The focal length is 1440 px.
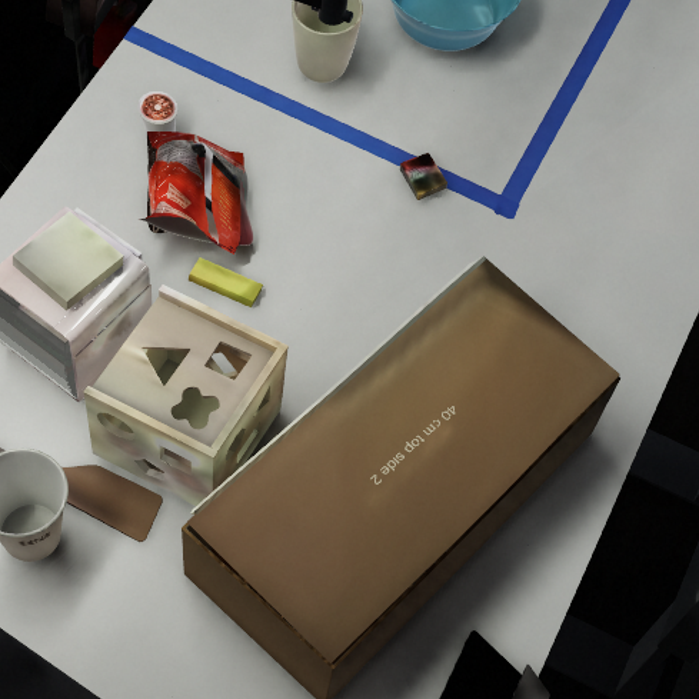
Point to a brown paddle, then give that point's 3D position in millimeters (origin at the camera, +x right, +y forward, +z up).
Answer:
[106, 486], at (-247, 1453, -140)

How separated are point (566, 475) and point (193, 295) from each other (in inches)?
17.66

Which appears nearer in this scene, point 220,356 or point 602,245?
point 220,356

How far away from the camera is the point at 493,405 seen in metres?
1.394

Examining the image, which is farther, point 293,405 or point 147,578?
point 293,405

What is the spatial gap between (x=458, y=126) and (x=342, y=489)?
0.576 m

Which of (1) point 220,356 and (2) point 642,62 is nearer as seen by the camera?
(1) point 220,356

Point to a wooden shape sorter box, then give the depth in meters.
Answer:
(173, 465), 1.399 meters

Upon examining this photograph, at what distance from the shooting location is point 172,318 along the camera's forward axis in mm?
1413

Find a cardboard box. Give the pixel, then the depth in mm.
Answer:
(329, 556), 1302 mm

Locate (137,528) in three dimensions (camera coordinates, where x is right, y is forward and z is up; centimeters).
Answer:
(-21.3, 143.6, -18.0)

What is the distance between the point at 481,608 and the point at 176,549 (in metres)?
0.310

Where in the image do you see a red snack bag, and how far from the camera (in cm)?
[206, 196], 156.9 cm

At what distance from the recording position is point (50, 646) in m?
1.373

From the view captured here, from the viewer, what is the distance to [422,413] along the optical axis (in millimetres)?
1379

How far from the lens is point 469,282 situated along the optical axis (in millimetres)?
1448

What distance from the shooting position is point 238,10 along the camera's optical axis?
1.784 meters

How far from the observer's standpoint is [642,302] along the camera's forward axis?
1629 millimetres

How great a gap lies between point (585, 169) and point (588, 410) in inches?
16.05

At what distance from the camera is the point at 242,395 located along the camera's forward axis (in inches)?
54.30

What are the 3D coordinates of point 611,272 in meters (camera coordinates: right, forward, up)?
(0.297, 1.645, 0.088)
